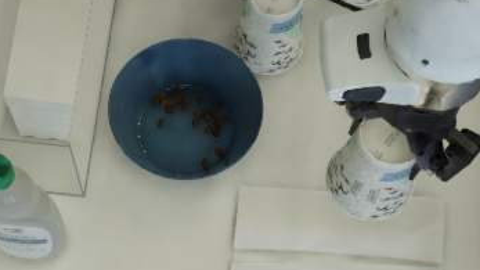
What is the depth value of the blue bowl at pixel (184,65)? around 114.5 cm
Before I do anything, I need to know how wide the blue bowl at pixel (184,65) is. around 17.6 cm
